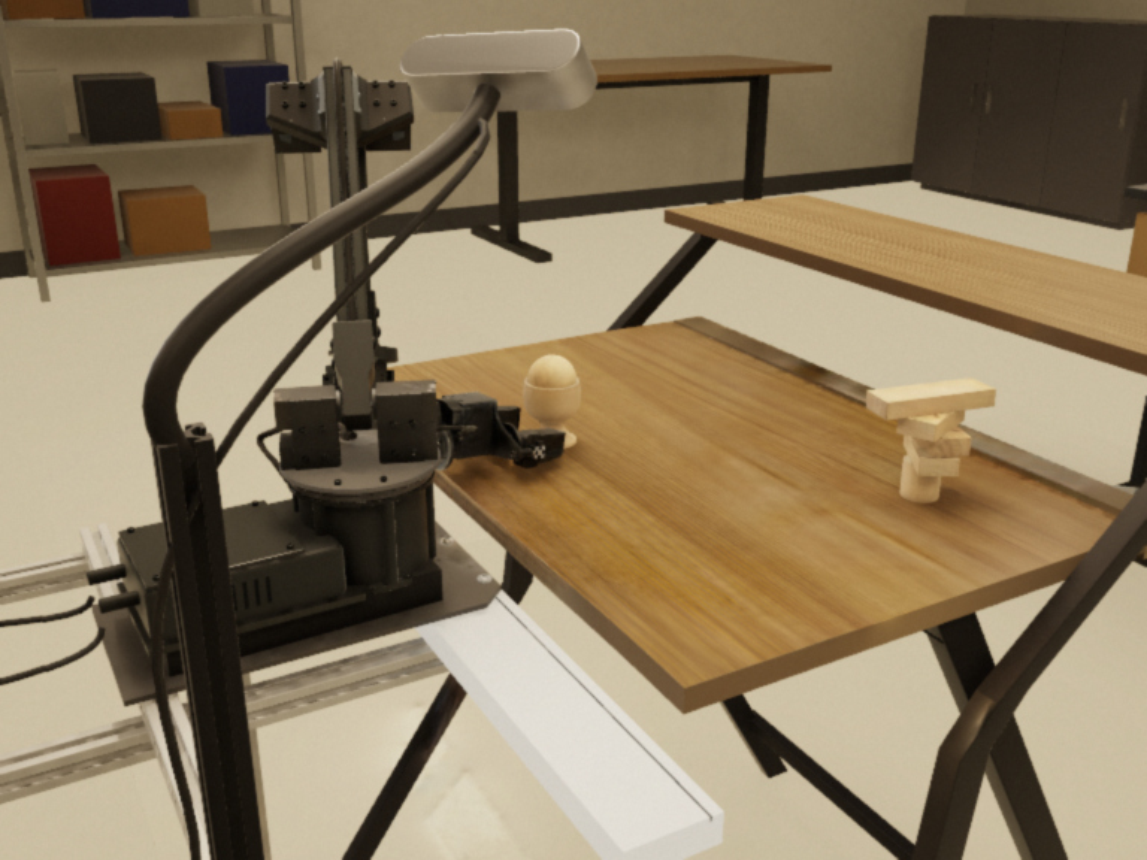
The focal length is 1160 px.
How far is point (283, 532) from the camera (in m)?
0.727
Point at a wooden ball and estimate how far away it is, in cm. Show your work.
Pixel: (565, 376)
Edge pixels: (528, 371), (574, 371)
Size in the image = 574 - 528 = 46 px
Actual size ≈ 3.9 cm
Distance from the camera = focal length * actual size / size in the image = 1160 * 3.9 / 46 = 98.3 cm
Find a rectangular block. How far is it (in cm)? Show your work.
Pixel: (886, 400)
Edge pixels: (866, 406), (996, 390)
Size in the image = sqrt((996 - 866)^2 + (406 - 390)^2) = 131 px
Actual size ≈ 10.1 cm
Distance from the camera = focal length * actual size / size in the image = 1160 * 10.1 / 131 = 89.4 cm
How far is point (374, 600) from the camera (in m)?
0.742
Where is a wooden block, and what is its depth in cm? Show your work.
Pixel: (955, 448)
Edge pixels: (924, 450), (971, 437)
Size in the image = sqrt((971 - 924)^2 + (450 - 437)^2) = 49 px
Actual size ≈ 3.5 cm
Distance from the camera = focal length * actual size / size in the image = 1160 * 3.5 / 49 = 82.9 cm
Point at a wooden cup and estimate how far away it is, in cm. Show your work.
Pixel: (554, 411)
Edge pixels: (528, 413), (576, 413)
Size in the image = 576 - 528 = 48 px
Actual size ≈ 4.0 cm
Distance from the camera = focal length * actual size / size in the image = 1160 * 4.0 / 48 = 96.7 cm
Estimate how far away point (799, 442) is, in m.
1.012
